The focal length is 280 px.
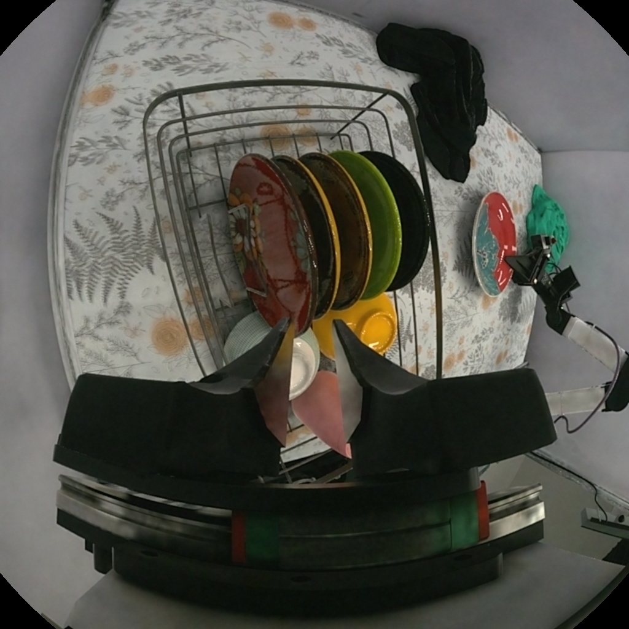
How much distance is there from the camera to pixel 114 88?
18.4 cm

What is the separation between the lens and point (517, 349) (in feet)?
2.321

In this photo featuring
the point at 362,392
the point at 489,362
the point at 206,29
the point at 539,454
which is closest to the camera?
the point at 362,392

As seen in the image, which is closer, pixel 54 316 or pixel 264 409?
pixel 264 409

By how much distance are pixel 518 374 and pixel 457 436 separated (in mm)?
14

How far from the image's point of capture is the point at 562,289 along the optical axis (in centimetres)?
48.9

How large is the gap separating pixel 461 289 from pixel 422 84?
38.5cm

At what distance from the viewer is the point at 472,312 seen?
0.528m

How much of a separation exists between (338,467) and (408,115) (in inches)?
20.26

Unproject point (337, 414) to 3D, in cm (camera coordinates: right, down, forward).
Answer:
(2.4, 10.6, 28.2)

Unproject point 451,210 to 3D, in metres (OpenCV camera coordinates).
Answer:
(0.245, -0.185, 0.437)

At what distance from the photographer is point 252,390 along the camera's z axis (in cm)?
6.2

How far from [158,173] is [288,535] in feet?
1.058

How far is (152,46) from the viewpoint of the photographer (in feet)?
0.600

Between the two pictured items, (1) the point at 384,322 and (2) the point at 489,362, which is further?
(2) the point at 489,362

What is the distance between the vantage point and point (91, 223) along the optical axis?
22.0cm

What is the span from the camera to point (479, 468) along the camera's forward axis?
2.786 ft
